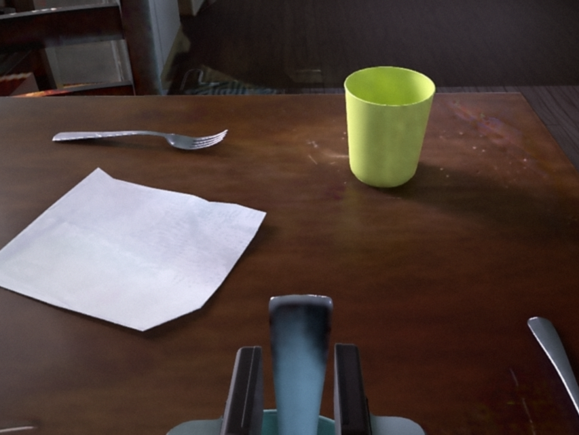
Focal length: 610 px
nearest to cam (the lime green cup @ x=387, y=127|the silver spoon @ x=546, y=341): silver spoon
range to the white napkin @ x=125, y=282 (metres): 0.440
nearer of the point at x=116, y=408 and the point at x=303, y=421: point at x=303, y=421
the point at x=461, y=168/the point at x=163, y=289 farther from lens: point at x=461, y=168
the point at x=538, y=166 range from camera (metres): 0.561
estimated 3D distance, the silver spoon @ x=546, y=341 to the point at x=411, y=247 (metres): 0.124
